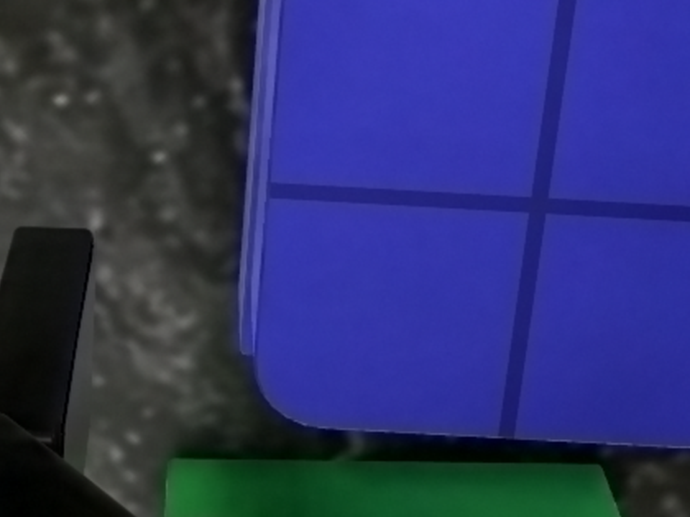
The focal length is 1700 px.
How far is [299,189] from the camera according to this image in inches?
7.47

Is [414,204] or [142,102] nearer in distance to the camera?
[414,204]

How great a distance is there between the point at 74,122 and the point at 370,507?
67 mm

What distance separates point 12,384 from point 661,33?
9.0cm

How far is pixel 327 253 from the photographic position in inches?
7.62

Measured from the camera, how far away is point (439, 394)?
0.202m

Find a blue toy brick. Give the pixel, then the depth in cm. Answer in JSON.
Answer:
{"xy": [593, 73], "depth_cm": 18.6}

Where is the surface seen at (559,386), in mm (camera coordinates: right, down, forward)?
(25, 15, 203)

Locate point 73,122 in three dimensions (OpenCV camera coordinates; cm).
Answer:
(-3.6, -1.8, 22.4)

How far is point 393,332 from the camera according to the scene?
7.81 inches

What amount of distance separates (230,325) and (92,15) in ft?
0.160

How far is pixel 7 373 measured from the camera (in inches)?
4.99

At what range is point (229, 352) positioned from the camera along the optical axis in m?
0.240

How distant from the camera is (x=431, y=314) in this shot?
198 mm

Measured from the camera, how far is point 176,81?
0.728 feet

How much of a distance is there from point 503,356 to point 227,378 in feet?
0.178
